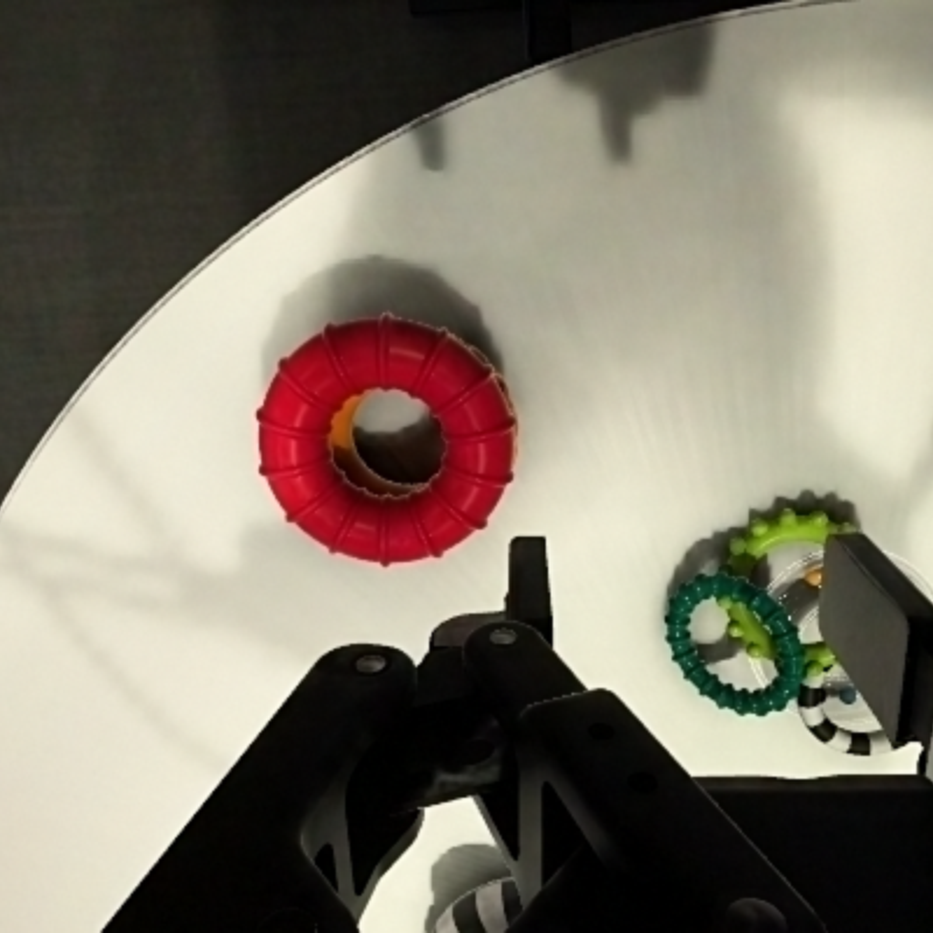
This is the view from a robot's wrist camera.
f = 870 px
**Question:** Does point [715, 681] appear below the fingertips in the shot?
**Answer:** Yes.

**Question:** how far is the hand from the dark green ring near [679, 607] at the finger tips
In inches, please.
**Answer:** 8.2in.

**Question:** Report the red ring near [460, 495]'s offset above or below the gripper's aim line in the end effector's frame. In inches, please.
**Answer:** 1.5in down.

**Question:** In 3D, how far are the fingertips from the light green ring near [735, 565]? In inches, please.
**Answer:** 8.1in.

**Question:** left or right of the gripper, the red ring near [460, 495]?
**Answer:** Left.

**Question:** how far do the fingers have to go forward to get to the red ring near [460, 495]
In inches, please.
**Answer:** 5.4in.

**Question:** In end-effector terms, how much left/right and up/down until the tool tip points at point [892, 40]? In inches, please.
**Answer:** 4.0in right; 4.6in up.

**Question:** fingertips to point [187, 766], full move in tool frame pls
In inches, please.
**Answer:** 7.4in left; 7.7in down; 7.3in forward.

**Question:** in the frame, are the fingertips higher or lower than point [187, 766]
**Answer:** Higher.

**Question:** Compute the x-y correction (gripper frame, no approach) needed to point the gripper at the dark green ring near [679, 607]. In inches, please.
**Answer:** 1.5in right; 4.1in down.

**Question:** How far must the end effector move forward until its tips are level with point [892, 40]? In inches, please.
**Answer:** 7.4in.

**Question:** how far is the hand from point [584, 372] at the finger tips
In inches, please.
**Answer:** 7.4in.

